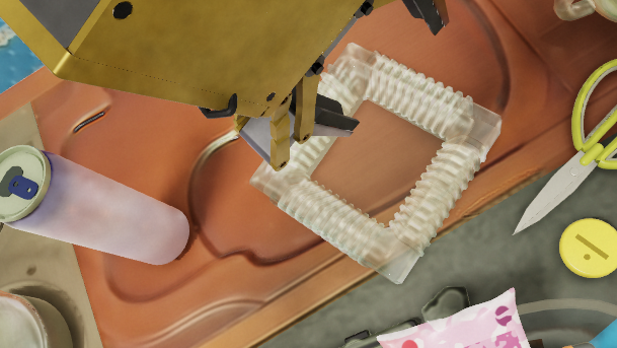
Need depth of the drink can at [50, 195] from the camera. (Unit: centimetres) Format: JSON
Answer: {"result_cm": 37.1}
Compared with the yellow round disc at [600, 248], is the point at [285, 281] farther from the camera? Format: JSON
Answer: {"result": true}
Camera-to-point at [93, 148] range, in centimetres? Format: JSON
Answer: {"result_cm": 60.3}
